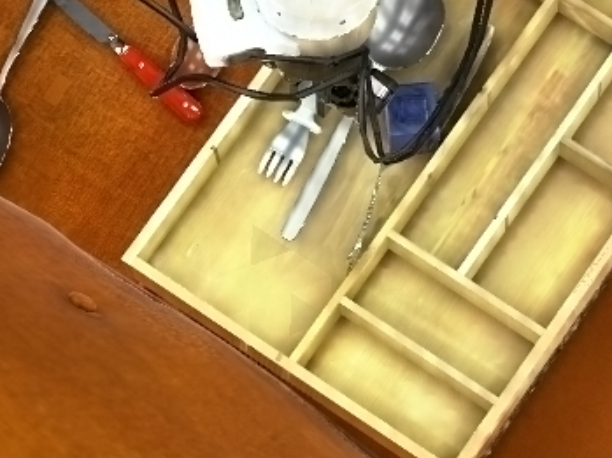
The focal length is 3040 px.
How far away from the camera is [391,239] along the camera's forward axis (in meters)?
2.266

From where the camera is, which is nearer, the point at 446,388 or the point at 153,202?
the point at 446,388

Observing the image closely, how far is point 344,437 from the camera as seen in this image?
2.258 meters

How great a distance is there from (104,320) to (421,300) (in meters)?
0.254

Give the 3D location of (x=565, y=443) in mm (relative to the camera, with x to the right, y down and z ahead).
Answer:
(202, 166, 2372)

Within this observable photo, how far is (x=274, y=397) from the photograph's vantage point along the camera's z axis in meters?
2.218

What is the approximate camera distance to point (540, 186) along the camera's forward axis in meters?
2.304

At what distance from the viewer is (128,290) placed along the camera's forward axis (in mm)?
2263

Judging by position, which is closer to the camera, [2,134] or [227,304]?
[227,304]

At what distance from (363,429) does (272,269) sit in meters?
0.144

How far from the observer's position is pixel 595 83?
2289 mm

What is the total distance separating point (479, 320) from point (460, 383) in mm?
66

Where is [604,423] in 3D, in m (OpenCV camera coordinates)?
(0.232, 0.151, 2.374)

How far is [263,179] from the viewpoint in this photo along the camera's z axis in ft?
7.611

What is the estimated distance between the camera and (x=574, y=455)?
236.9 cm

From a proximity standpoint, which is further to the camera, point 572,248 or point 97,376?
point 572,248

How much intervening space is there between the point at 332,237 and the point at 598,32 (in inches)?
10.18
